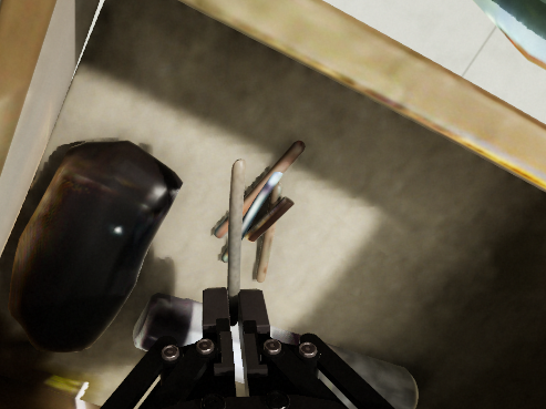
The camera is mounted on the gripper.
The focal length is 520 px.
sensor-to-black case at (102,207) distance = 179 millimetres
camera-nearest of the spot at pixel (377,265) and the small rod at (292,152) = the small rod at (292,152)
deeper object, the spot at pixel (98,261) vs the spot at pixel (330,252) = the spot at pixel (330,252)
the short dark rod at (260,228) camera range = 207 millimetres
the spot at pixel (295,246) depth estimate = 224 millimetres
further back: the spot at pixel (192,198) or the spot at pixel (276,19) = the spot at pixel (192,198)
